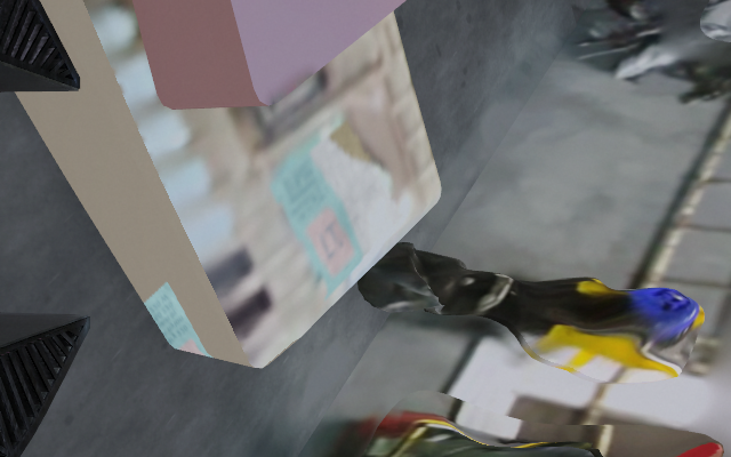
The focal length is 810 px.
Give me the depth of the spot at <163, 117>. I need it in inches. It's about 15.5 inches away.
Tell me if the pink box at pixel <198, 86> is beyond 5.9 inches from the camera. Yes
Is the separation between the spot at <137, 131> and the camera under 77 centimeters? Yes
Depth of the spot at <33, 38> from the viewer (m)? 0.167 meters, roughly.
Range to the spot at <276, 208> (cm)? Approximately 45.2 centimeters.
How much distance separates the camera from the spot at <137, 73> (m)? It's roughly 0.382 meters from the lens.
